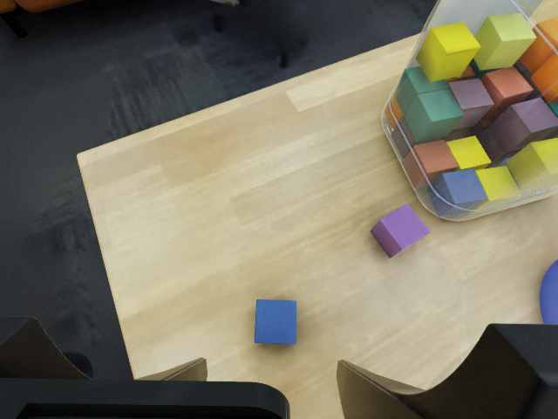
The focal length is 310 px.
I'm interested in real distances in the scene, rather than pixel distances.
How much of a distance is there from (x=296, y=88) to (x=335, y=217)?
135 mm

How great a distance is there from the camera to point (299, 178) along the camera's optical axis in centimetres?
25.6

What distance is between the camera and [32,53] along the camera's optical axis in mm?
1312

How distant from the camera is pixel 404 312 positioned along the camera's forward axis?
8.50 inches

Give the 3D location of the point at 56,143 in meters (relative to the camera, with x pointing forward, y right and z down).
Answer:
(1.138, -0.824, -0.244)

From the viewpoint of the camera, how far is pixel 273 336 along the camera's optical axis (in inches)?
7.28

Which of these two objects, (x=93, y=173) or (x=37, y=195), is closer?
(x=93, y=173)

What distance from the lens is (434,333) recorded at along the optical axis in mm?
211

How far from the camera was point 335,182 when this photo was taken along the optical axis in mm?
256

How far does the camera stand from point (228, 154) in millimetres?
265

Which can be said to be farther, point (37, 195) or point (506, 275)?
point (37, 195)

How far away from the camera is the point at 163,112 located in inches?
47.25

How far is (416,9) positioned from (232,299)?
1.735 meters

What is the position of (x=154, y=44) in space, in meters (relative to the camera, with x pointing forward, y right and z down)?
(1.343, -0.543, -0.722)

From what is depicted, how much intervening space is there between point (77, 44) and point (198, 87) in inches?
23.50

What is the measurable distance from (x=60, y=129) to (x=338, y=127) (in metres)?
1.269

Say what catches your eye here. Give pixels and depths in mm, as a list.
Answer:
- blue cube (278,320): 188 mm
- purple cube (398,227): 213 mm
